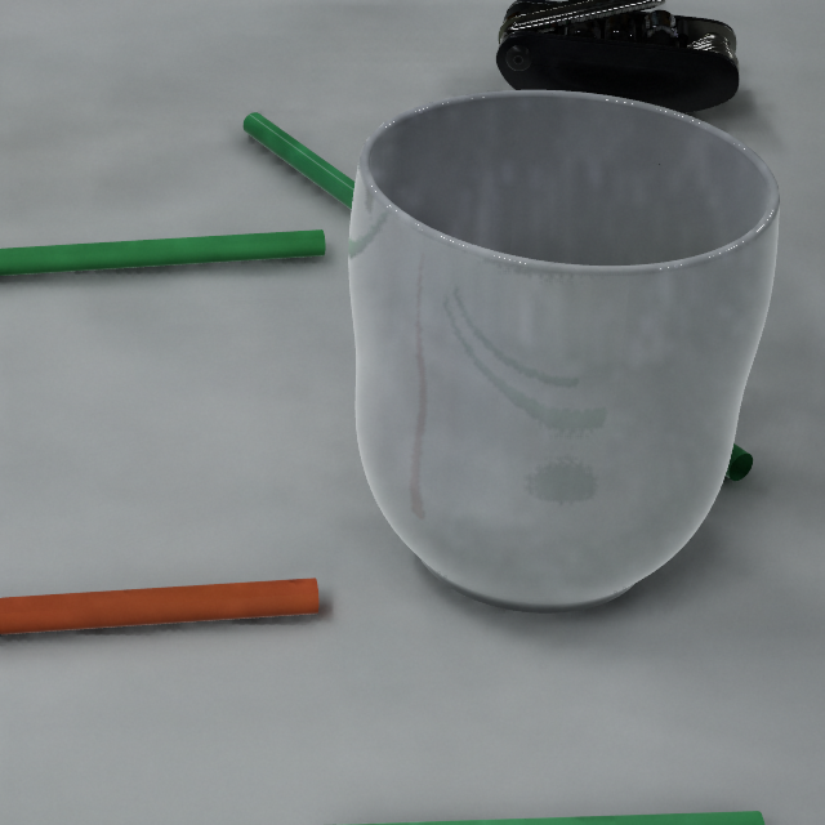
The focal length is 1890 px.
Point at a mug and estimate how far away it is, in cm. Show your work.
Pixel: (495, 226)
Edge pixels: (526, 611), (578, 91)
Apparent size = sqrt((578 - 526)^2 + (611 - 91)^2) = 523 px
Actual size: about 12.3 cm
Distance from the camera = focal length * actual size / apparent size = 1890 * 12.3 / 523 = 44.4 cm
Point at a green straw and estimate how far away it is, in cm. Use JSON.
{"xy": [255, 121], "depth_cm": 64.8}
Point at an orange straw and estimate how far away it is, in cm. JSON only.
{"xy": [280, 596], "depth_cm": 42.0}
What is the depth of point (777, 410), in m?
0.516
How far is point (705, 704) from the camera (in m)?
0.407
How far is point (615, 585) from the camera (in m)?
0.420
